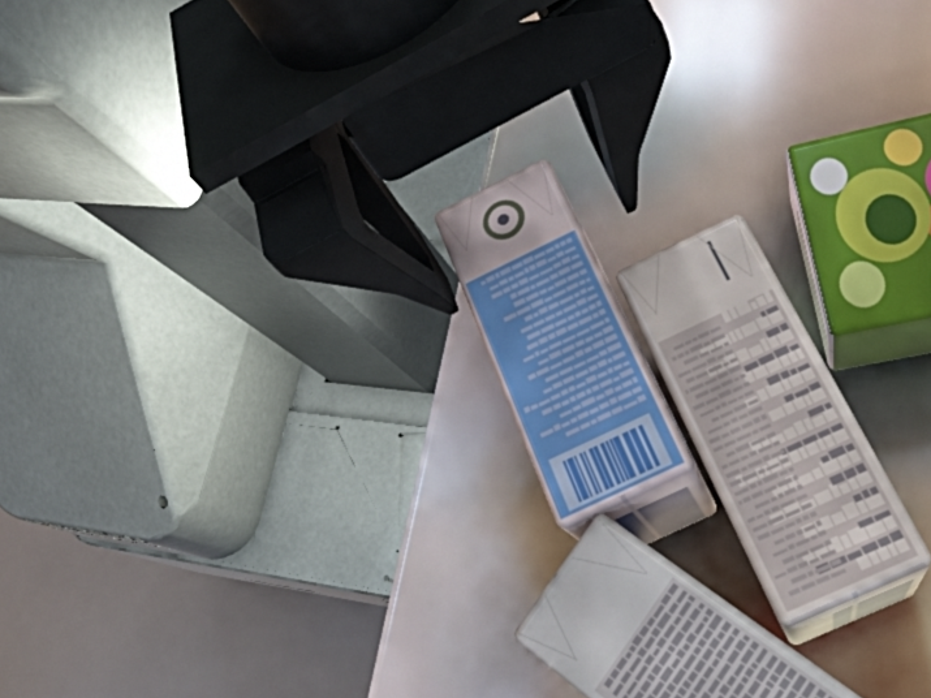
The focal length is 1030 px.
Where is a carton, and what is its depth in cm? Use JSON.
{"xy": [582, 440], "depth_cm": 27.2}
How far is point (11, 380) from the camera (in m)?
0.874
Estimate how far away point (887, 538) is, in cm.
24.4
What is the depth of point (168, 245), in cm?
69.8
